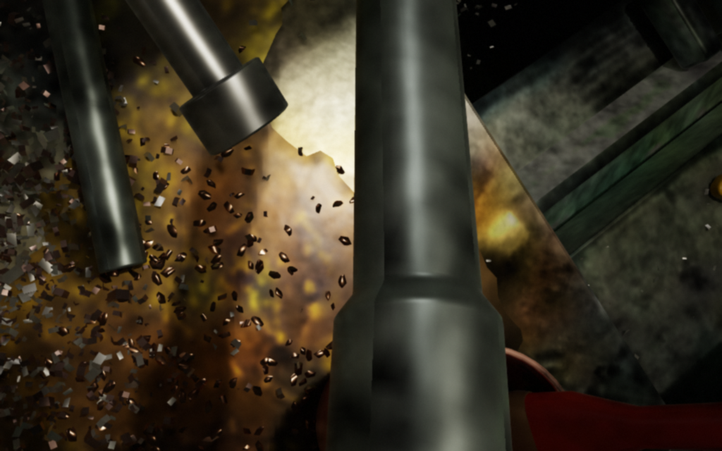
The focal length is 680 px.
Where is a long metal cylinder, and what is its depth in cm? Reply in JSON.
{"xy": [109, 199], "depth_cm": 20.2}
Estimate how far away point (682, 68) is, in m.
0.380
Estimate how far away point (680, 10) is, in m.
0.355
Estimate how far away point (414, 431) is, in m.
0.086
